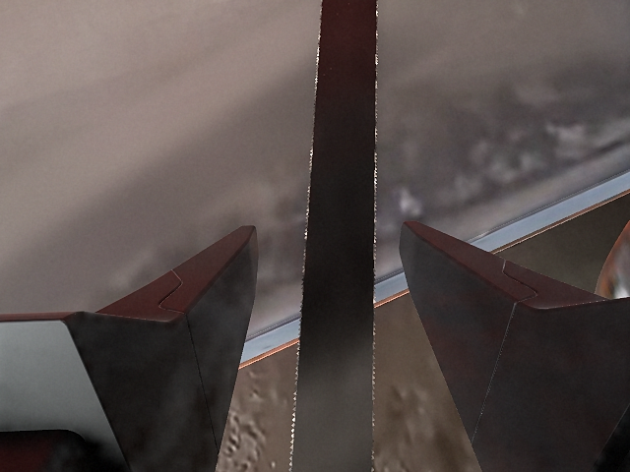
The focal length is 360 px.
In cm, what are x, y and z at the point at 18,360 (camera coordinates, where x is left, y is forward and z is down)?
(2.8, 3.4, 1.2)

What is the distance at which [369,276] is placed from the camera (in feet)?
0.379

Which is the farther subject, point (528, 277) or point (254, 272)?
point (254, 272)

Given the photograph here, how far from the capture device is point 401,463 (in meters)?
0.268

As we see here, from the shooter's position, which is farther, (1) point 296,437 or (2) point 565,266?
(2) point 565,266

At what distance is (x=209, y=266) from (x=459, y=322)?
5.3 cm

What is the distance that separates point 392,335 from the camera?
293mm

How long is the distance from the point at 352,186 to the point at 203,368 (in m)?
0.080

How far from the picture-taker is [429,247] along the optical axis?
8.6 cm

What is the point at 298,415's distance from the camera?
0.104 m

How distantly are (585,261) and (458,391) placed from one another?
1.007ft

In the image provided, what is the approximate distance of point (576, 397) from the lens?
0.048 meters

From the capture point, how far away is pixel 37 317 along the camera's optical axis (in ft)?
0.107

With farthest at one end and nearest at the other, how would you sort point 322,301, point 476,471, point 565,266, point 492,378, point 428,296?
point 565,266
point 476,471
point 322,301
point 428,296
point 492,378

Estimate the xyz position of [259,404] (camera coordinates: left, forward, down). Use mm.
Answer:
(43, 278, 130)

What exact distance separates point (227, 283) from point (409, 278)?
51mm

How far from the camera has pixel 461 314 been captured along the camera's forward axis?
74 millimetres
